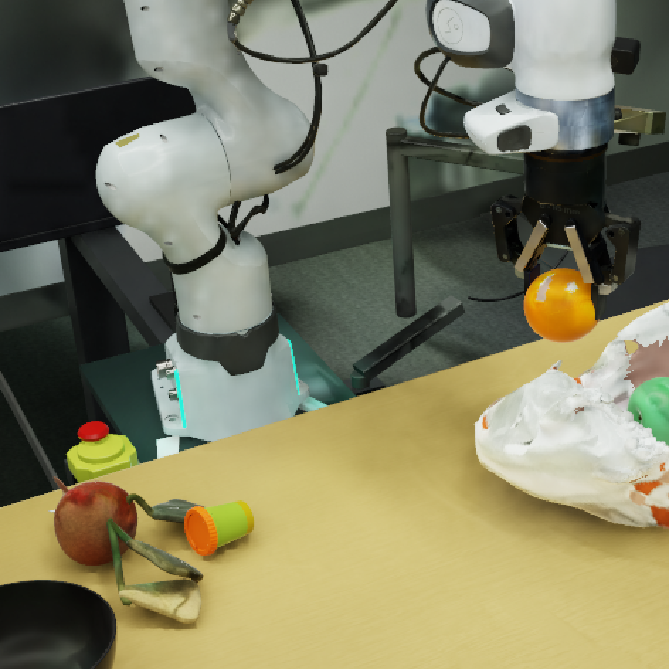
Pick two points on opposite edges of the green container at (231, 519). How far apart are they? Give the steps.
Actual size ≈ 3.7 cm
Edges: (226, 503), (237, 538)
Apparent size = √((237 − 226)² + (538 − 503)²) = 37 px
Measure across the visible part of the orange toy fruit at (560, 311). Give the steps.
Actual size ≈ 6.9 cm
Edges: (551, 270), (567, 342)
Apparent size = √((567 − 551)² + (342 − 270)²) = 74 px
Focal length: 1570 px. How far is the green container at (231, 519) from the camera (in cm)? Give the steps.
Depth = focal length × actual size ÷ apparent size = 1570 × 3.7 ÷ 37 = 157.0 cm
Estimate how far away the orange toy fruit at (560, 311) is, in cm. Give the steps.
Depth = focal length × actual size ÷ apparent size = 1570 × 6.9 ÷ 74 = 146.4 cm
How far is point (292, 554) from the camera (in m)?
1.541
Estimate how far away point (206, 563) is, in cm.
153.3
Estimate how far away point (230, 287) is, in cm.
178.5
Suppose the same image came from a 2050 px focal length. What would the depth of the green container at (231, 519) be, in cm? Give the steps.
Depth = focal length × actual size ÷ apparent size = 2050 × 3.7 ÷ 37 = 205.0 cm
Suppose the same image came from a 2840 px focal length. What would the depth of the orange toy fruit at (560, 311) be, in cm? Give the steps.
Depth = focal length × actual size ÷ apparent size = 2840 × 6.9 ÷ 74 = 264.8 cm
